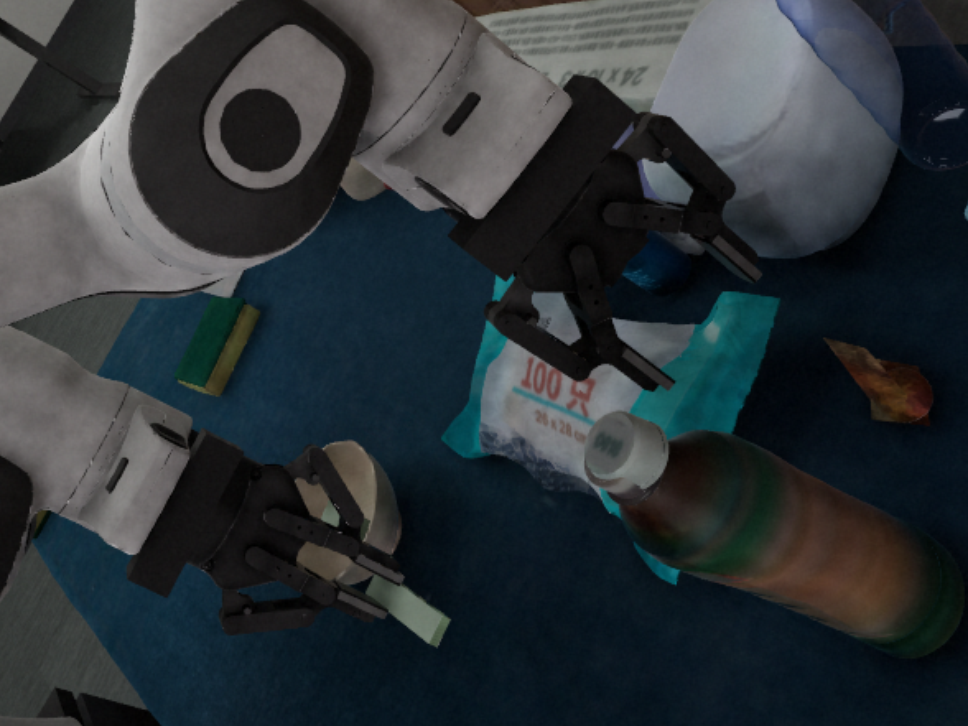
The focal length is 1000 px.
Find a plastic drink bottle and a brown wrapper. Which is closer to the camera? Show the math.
Plastic drink bottle: pixel (792, 524), depth ≈ 40.8 cm
Brown wrapper: pixel (884, 390), depth ≈ 55.0 cm
Compare the depths: 40.8 < 55.0
Closer to the camera: plastic drink bottle
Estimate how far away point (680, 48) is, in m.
0.644
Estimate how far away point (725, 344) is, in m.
0.605
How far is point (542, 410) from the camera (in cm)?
69.1
